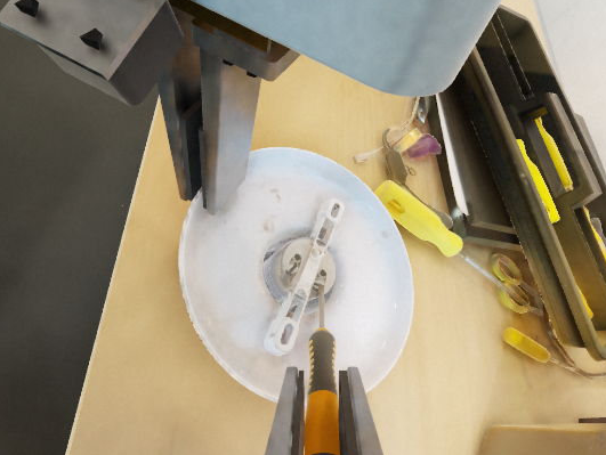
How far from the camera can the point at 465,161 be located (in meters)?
0.357

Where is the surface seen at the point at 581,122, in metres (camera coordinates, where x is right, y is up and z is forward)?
(0.404, 0.152, 0.551)

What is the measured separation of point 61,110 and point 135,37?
108.0 cm

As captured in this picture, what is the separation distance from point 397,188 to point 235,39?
22.2 centimetres

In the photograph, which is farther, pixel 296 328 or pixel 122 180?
pixel 122 180

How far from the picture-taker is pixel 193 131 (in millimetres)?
159

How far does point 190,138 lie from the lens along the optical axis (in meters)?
0.159

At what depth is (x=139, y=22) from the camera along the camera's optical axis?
8.4 centimetres

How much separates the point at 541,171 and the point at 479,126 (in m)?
0.080

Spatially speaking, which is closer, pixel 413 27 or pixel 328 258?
pixel 413 27

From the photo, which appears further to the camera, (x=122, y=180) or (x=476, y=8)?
(x=122, y=180)

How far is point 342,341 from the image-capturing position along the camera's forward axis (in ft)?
0.702

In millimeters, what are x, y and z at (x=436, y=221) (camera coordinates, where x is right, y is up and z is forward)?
(110, 4, 316)

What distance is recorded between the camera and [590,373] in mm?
383

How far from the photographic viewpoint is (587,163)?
14.19 inches

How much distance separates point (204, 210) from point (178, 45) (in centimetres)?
10.6

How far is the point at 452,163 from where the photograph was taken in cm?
35.8
